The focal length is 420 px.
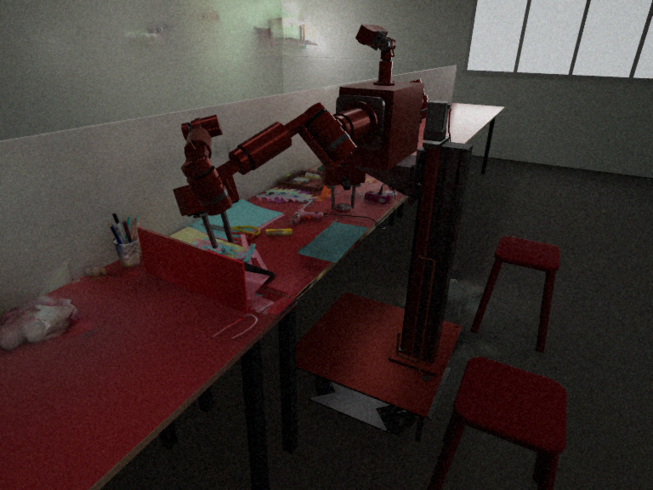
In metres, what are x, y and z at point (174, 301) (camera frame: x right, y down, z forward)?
(-0.400, 0.149, 1.115)

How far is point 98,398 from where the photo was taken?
31.99 inches

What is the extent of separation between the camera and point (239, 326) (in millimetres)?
1025

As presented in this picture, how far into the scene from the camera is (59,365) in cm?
89.2

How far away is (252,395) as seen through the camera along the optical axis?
1198mm

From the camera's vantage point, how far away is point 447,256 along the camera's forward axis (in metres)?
1.398

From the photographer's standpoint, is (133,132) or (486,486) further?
(486,486)

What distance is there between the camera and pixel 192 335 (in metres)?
0.990

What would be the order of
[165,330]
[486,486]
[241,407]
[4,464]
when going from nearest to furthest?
1. [4,464]
2. [165,330]
3. [486,486]
4. [241,407]

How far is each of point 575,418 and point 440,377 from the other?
26.53 inches

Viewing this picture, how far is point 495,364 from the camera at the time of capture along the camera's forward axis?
1.356 m

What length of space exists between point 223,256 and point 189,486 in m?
0.917

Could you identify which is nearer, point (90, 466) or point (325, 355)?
point (90, 466)

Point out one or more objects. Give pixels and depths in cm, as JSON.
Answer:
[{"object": "red stool", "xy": [498, 403], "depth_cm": 120.9}, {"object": "red divider board", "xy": [212, 282], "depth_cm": 109.9}]

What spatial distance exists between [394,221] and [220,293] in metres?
2.581

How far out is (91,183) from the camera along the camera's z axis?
1183 mm

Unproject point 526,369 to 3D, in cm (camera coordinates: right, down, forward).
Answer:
(94.3, 58.6, 199.4)

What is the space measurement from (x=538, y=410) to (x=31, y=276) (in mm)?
1412
